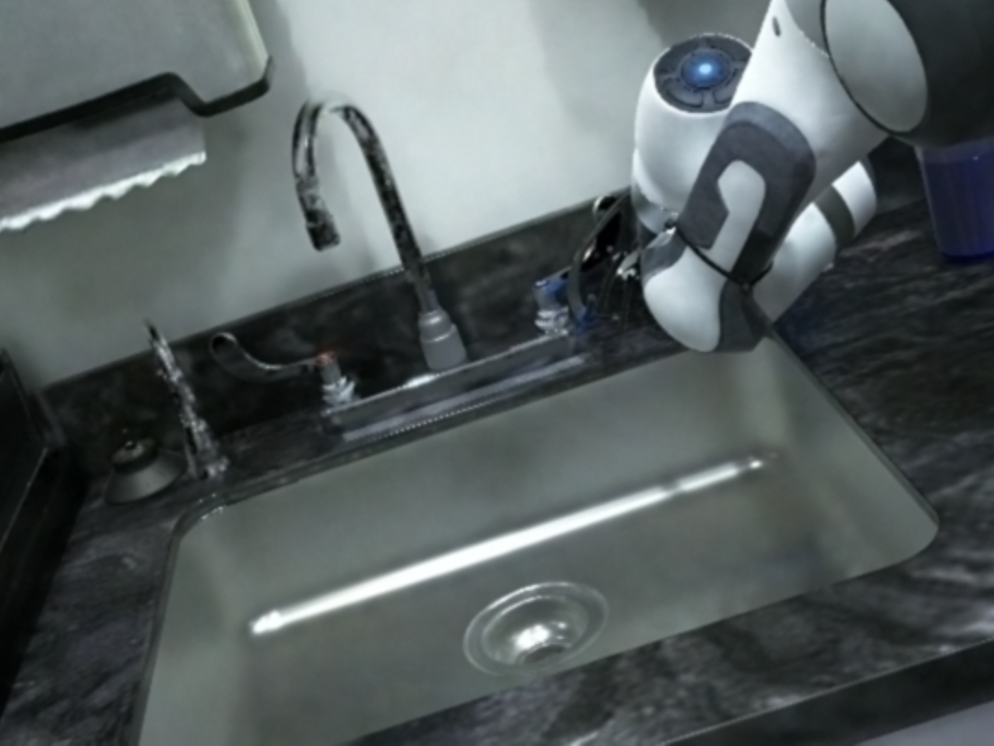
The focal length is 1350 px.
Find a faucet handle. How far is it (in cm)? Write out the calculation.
Pixel: (224, 343)
Edge pixels: (211, 352), (340, 375)
Span in pixels = sqrt((340 - 211)**2 + (375 - 352)**2) = 131 px
Physical span ~ 12.0 cm
Distance = focal length * physical span / span in pixels = 1350 * 12.0 / 131 = 123.7 cm
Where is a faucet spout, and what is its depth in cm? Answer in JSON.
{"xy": [308, 119], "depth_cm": 103.6}
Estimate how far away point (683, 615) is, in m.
1.044
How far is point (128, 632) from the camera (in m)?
1.002
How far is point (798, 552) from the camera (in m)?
1.063
